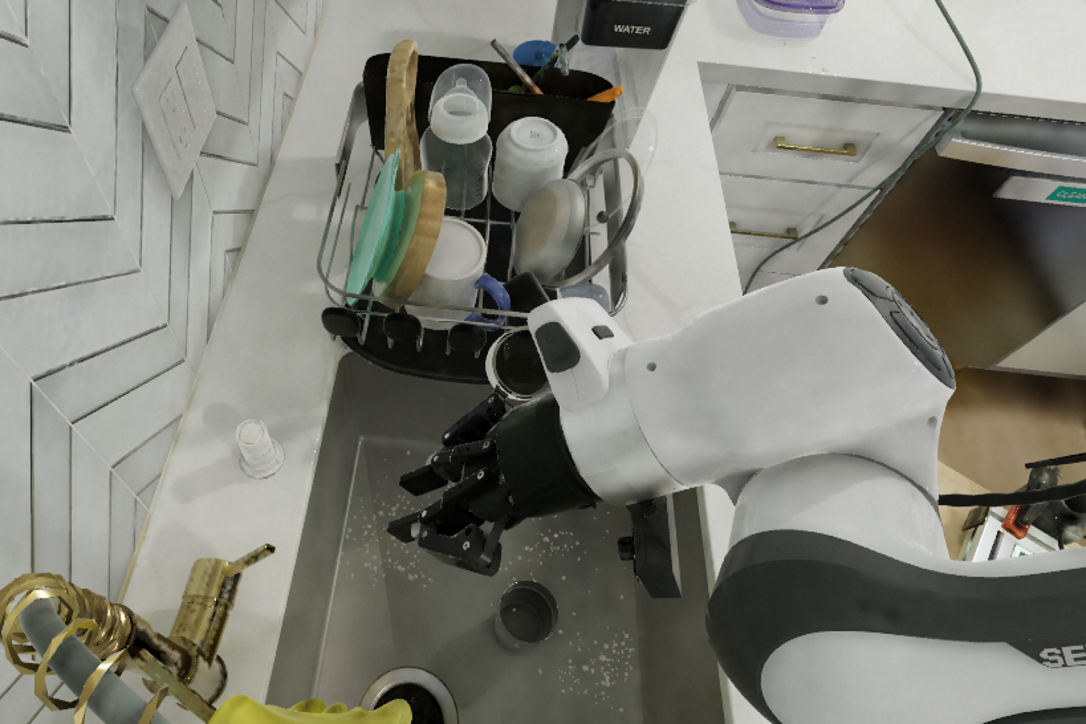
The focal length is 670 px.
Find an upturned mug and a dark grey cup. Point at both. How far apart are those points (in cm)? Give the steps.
Upturned mug: pixel (521, 173), depth ≈ 77.3 cm
Dark grey cup: pixel (520, 609), depth ≈ 84.1 cm
Offset in the image plane ≈ 52.8 cm
Depth offset = 84.1 − 77.3 = 6.8 cm
Total distance = √(offset in the image plane² + depth offset²) = √(52.8² + 6.8²) = 53.2 cm
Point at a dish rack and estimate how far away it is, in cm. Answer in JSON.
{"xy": [463, 354], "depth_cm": 76.9}
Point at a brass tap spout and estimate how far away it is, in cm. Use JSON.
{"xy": [131, 639], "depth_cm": 39.2}
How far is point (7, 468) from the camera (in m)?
0.431
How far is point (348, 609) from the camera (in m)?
0.836
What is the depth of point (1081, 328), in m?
1.656
